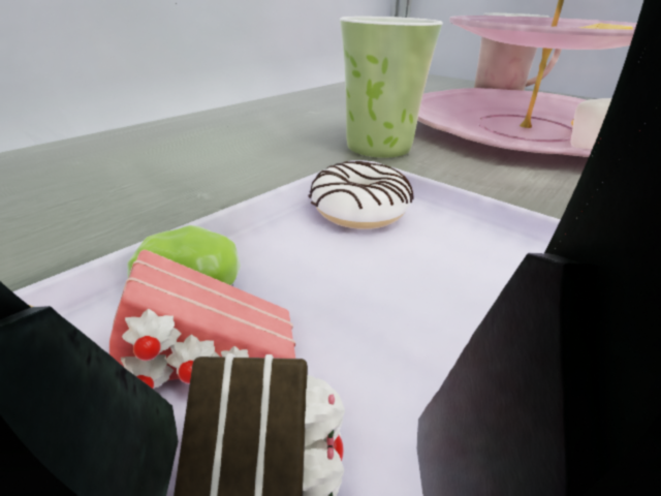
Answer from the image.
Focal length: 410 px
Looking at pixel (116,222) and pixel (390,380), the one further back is pixel (116,222).
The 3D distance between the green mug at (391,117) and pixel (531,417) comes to 34.3 centimeters.
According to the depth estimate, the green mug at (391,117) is 35.6 centimeters from the camera.
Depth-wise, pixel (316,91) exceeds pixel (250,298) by 45.3 centimeters.
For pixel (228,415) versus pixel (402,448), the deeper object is pixel (402,448).
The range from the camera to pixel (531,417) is 4.2 centimeters.
